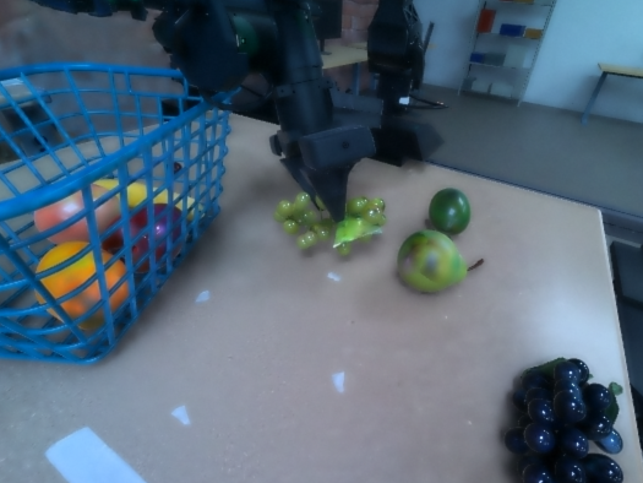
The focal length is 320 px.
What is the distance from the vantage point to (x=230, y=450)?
0.797 feet

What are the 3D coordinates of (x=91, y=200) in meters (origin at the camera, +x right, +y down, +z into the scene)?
(-0.133, -0.025, 0.211)

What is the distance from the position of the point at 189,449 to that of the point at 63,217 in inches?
10.56

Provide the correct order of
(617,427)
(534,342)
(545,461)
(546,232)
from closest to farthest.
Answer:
(545,461) → (617,427) → (534,342) → (546,232)

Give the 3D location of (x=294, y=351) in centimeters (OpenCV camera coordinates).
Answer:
(-2.1, 10.0, 30.4)

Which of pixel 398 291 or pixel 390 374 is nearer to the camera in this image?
pixel 390 374

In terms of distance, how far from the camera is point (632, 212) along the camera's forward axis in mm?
499

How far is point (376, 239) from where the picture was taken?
43.5cm

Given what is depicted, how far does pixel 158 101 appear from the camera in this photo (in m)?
0.44

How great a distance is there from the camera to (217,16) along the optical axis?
225 mm

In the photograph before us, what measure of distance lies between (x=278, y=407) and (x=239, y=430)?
3.1 centimetres

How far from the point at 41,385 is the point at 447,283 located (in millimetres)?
358

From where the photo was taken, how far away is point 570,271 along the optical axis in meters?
0.38

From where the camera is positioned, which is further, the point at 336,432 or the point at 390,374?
the point at 390,374

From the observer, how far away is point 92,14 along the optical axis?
613 mm

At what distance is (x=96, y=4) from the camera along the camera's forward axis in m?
0.59

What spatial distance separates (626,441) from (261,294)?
0.34 metres
